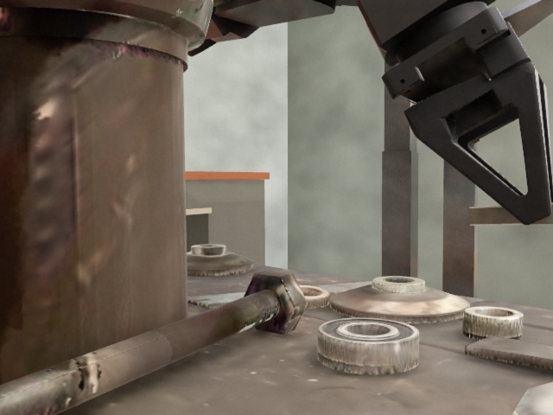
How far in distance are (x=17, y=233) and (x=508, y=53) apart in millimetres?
240

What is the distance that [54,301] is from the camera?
0.20 m

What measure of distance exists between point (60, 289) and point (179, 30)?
109mm

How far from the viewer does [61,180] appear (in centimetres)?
20.3

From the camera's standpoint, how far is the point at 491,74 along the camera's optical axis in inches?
11.56

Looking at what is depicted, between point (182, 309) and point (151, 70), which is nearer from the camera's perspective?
point (151, 70)

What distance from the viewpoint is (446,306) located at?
0.31m

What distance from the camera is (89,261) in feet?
0.68

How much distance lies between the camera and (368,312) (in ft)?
0.99

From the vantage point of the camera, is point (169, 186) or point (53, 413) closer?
point (53, 413)

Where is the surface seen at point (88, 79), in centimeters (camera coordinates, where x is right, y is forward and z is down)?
(-6.7, 20.4, -4.5)

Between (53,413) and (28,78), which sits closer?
(53,413)

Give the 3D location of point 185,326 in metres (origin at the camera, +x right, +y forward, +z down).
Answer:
(-0.035, 0.220, 0.045)

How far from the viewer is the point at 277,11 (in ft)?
1.39

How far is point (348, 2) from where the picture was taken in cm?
38.8

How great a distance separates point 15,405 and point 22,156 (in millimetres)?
86

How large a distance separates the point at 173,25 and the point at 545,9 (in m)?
0.21

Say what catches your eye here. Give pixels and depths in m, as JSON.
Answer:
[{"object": "sealed ball bearing", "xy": [380, 356], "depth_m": 0.216}, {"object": "metal pulley", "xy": [219, 261], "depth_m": 0.455}, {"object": "steel bolt", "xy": [69, 379], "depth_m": 0.172}]
